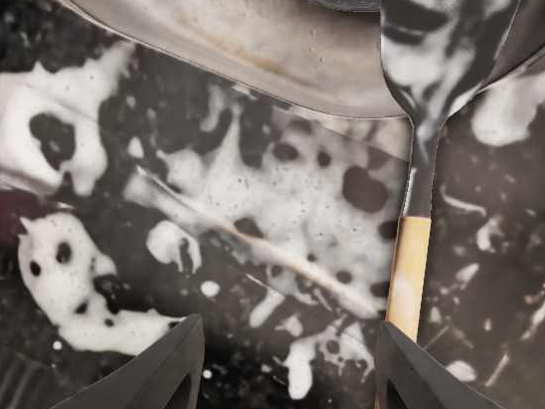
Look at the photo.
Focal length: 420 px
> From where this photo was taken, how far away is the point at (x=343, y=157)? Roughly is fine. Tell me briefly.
Estimated at 25 cm.
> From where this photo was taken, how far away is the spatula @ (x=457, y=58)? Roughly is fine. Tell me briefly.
Estimated at 21 cm.
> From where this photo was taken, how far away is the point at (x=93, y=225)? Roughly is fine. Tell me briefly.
Estimated at 29 cm.
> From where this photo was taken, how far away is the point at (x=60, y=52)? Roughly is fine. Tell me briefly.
Estimated at 27 cm.
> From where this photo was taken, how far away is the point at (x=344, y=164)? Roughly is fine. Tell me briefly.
Estimated at 25 cm.
